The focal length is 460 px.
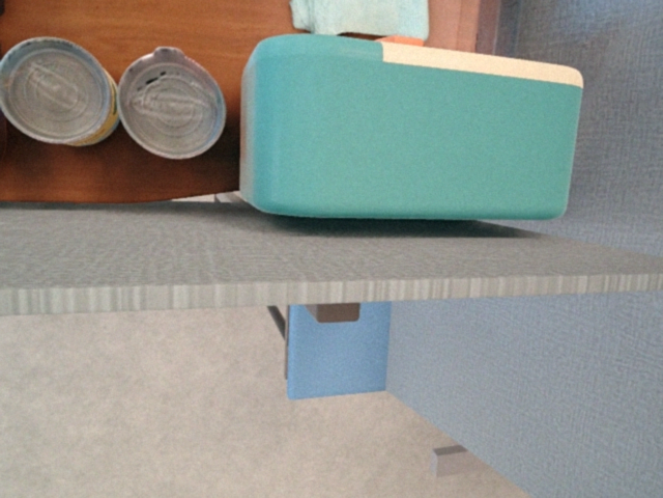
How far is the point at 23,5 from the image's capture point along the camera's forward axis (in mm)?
333

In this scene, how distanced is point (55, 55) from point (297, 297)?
0.258 meters

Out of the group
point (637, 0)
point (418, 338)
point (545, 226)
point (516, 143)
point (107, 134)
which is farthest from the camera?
point (418, 338)

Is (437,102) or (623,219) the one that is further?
(623,219)

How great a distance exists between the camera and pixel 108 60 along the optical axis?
35.4 cm

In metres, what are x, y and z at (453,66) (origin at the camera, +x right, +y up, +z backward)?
(0.071, 0.106, -0.269)

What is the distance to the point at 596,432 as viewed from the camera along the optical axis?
423mm

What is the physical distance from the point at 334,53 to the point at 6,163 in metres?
0.268

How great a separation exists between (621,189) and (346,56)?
286 mm

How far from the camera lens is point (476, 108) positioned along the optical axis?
0.909ft

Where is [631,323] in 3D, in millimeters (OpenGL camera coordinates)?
(255, -63, -392)

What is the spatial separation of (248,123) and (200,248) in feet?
0.376

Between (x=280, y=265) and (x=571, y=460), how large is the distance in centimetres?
40.9

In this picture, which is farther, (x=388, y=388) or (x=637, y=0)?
(x=388, y=388)

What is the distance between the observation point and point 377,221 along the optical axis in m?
0.387

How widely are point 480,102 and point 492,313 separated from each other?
0.310m

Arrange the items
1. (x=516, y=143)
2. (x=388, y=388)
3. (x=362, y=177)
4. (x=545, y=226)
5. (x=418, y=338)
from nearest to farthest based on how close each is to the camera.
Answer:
(x=362, y=177), (x=516, y=143), (x=545, y=226), (x=418, y=338), (x=388, y=388)

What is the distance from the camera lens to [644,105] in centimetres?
37.7

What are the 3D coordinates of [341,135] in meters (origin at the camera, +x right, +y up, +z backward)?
(0.005, 0.063, -0.257)

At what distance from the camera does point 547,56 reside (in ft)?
1.484

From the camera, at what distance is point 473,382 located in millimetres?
554

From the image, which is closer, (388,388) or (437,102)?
(437,102)

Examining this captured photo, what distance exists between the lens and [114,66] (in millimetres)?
356
